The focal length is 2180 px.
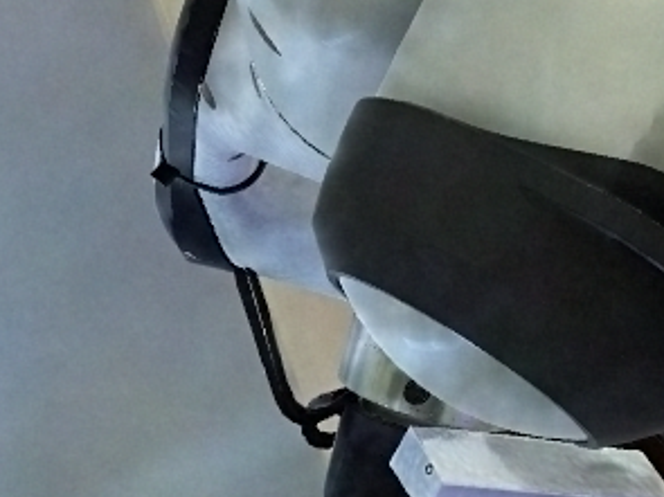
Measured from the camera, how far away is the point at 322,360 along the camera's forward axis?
1317mm

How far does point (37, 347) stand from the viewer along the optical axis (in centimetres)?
122.3

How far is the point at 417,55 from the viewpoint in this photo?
0.487 m

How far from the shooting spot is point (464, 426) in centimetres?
96.4

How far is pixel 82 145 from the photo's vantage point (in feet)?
3.806

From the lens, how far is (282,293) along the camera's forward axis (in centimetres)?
124.9

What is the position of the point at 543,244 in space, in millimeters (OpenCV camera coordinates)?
(44, -1, 449)

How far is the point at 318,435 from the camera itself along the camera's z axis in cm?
105.5

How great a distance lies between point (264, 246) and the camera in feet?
2.895

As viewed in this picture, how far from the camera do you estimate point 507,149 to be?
17.90 inches

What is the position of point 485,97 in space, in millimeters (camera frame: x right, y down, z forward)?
(33, -32, 466)
